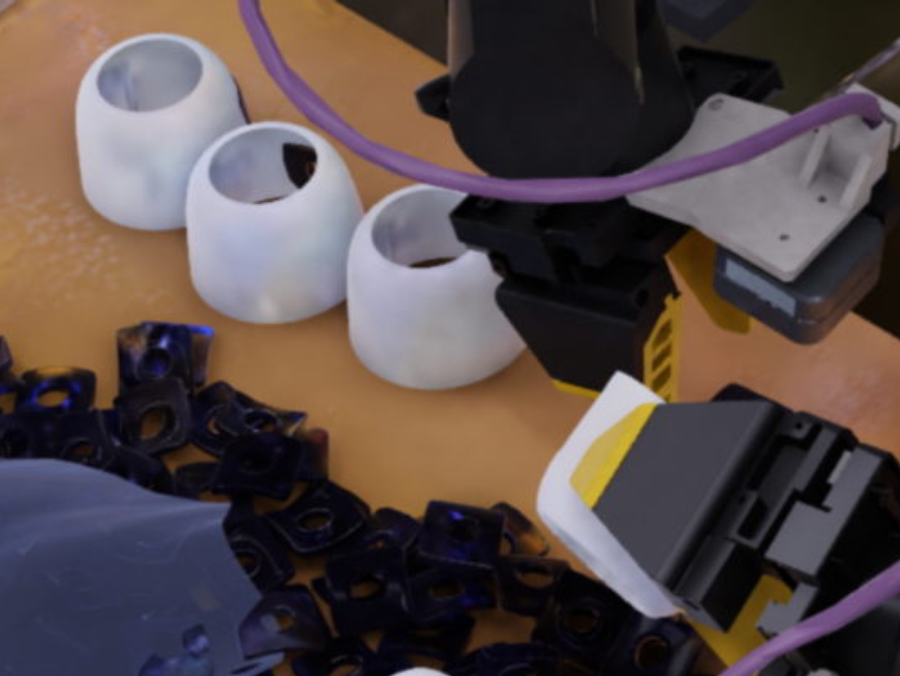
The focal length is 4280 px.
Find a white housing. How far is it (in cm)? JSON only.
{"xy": [246, 263], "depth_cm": 151.5}
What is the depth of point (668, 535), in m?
1.171
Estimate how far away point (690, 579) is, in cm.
116.9
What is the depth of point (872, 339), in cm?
149.1
